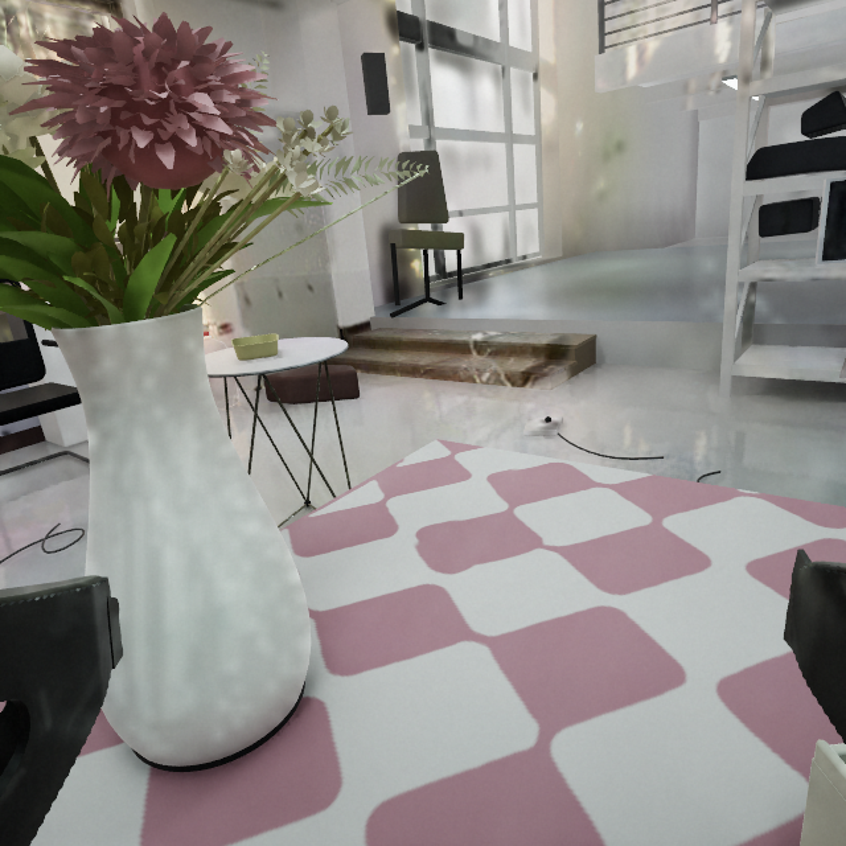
How far away is the white vase near x=235, y=608 from the hand's fingertips?
[A] 52 millimeters
[B] 103 millimeters
[C] 26 millimeters
[D] 204 millimeters
[D]
How far left or right of the fingertips is point x=707, y=829?
[A] right 105 millimeters
[B] left 105 millimeters
[A]
What's the sideways correction so the jaws line up with point x=181, y=533?
[A] left 105 millimeters
[B] right 105 millimeters
[A]
How distant is point x=350, y=787 from the gripper fingertips?
[A] 135 millimeters
[B] 227 millimeters
[B]
In the picture from the camera on the wrist, what's the up/down difference between point x=707, y=829 and the gripper's direction line?
[A] up 158 millimeters
[B] down 158 millimeters
[B]
In gripper-forward terms, how far away is point x=181, y=533 from the tips?
[A] 290 millimeters
[B] 158 millimeters
[B]
If the gripper moves 50 millimeters in the direction it points, is it still short of point x=707, y=829, or not?
[A] Yes
[B] No
[A]
